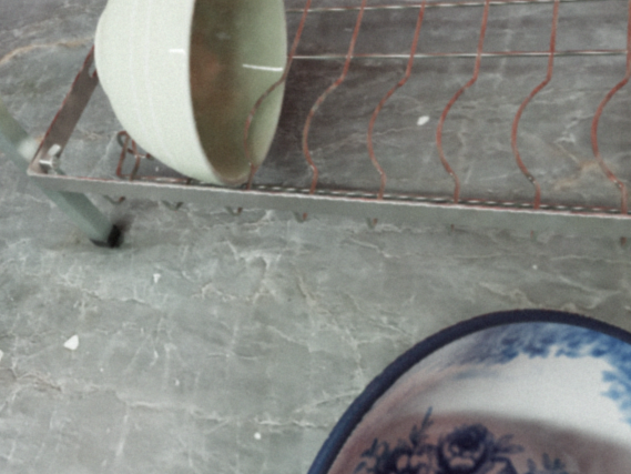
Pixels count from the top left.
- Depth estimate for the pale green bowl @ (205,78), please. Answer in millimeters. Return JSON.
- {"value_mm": 315}
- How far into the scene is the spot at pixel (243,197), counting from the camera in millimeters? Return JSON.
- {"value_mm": 245}
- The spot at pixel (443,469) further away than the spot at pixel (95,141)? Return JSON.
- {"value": false}
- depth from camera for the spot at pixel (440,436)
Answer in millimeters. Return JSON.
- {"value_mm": 137}
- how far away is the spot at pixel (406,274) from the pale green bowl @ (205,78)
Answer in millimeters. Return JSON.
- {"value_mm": 151}
